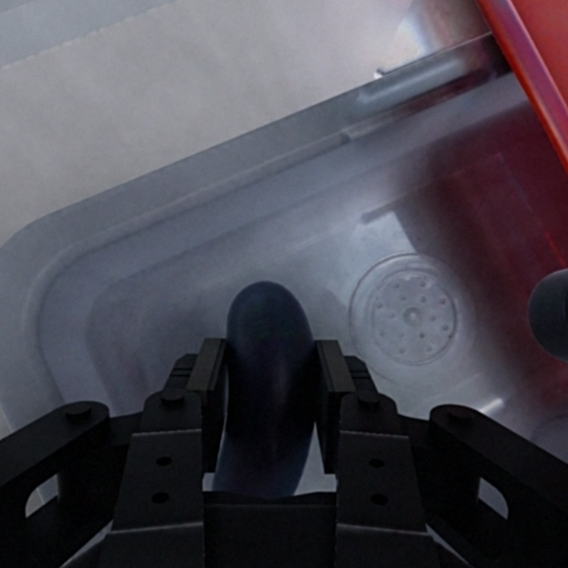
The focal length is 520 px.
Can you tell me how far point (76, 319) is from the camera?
199 millimetres

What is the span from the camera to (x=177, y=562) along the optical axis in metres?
0.06

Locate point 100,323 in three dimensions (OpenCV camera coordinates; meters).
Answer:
(-0.076, 0.016, 0.218)

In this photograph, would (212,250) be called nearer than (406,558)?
No

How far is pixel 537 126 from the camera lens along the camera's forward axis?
0.26 m

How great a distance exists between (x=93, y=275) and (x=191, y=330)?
5.4 centimetres

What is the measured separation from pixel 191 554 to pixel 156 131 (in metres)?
0.15

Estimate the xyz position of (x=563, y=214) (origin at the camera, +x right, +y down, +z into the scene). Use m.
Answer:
(0.139, -0.035, 0.261)

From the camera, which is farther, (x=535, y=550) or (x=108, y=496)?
(x=108, y=496)

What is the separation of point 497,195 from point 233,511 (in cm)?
22.3

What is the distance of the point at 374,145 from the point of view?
20.6 centimetres

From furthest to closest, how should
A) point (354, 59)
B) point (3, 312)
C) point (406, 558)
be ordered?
point (354, 59), point (3, 312), point (406, 558)

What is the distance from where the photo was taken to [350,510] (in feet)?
0.24

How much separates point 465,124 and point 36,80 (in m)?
0.18

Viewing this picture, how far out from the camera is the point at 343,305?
0.24 meters

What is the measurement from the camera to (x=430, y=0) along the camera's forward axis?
0.20 metres

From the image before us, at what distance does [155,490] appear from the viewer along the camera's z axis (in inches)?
3.01

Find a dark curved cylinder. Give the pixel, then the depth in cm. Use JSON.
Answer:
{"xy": [282, 365], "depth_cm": 14.0}
